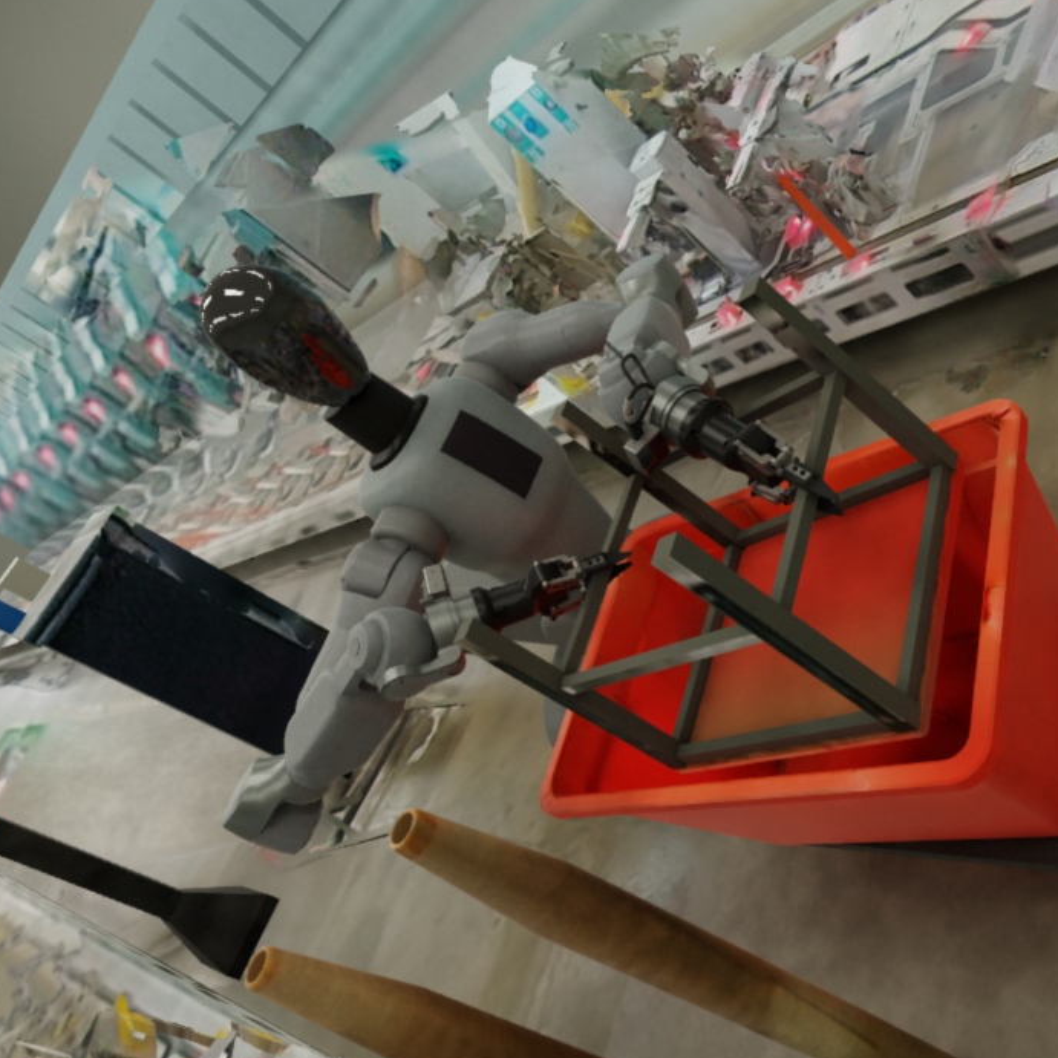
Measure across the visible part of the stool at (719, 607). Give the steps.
Real size: about 52.1 cm
Endpoints: (637, 750), (860, 365)
Size in the image = sqrt((860 - 637)^2 + (750 - 365)^2) = 445 px
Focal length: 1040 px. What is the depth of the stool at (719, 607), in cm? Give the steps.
Distance from the camera = focal length * real size / size in the image = 1040 * 52.1 / 445 = 121.8 cm
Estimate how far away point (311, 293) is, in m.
1.426
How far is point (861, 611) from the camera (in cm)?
118.0
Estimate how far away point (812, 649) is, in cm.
95.1
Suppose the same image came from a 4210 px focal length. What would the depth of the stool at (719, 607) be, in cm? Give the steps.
Distance from the camera = focal length * real size / size in the image = 4210 * 52.1 / 445 = 492.9 cm
